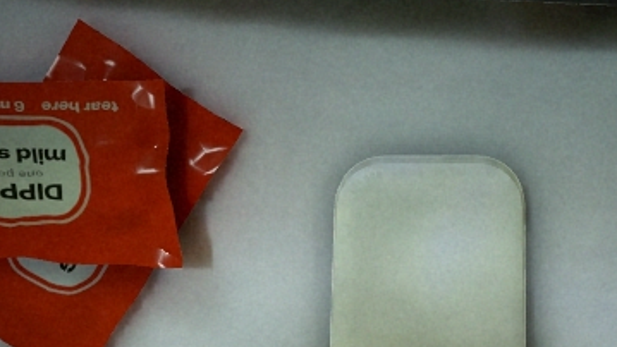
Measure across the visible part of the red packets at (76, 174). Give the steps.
Actual span ≈ 4.2 cm
Edges: (76, 80), (76, 264)
Apparent span = 264 - 80 = 184 px
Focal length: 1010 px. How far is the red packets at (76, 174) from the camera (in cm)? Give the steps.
Depth = focal length · actual span / apparent span = 1010 · 4.2 / 184 = 23.1 cm
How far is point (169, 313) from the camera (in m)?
0.251
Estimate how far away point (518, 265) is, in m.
0.236
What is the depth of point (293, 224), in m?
0.243
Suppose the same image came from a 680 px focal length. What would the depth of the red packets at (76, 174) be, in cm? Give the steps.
Depth = focal length · actual span / apparent span = 680 · 4.2 / 184 = 15.5 cm
